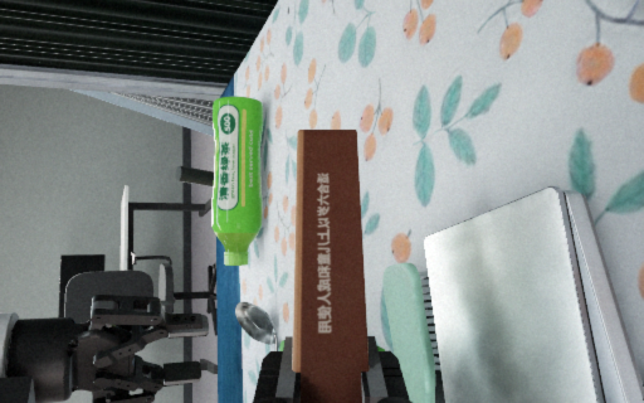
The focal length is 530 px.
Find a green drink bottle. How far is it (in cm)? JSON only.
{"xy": [244, 120], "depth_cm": 64.9}
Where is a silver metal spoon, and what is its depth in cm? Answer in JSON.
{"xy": [244, 310], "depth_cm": 62.7}
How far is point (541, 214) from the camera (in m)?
0.22
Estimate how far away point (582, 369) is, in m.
0.20
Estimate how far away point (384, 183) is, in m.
0.39
